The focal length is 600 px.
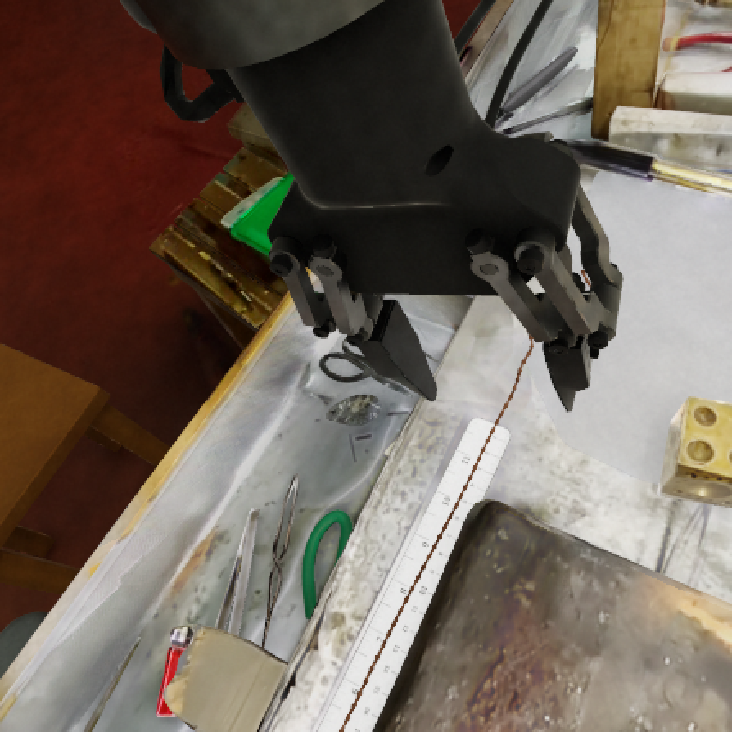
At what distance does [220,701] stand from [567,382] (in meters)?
0.251

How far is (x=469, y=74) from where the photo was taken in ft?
2.278

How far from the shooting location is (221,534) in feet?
1.978

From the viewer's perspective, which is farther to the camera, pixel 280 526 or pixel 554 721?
pixel 280 526

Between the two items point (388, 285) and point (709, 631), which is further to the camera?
point (709, 631)

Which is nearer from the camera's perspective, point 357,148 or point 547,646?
point 357,148

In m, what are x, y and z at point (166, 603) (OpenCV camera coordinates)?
(-0.187, 0.229, 0.584)

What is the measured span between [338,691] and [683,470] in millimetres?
194

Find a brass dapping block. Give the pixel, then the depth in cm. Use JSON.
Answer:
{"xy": [714, 454], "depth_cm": 26.0}

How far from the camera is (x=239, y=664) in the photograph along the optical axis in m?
0.323

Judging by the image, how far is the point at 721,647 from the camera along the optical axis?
0.228 m

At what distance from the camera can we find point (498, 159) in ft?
0.484

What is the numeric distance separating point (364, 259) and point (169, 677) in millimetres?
497

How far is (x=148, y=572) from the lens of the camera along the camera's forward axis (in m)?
0.552

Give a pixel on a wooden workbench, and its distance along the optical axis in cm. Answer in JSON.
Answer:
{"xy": [287, 403], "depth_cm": 64.7}

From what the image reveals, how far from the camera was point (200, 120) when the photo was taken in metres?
0.164

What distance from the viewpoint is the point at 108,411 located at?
1008 millimetres

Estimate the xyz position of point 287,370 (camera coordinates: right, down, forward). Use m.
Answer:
(-0.077, 0.007, 0.623)

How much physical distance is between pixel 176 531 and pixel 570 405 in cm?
44.0
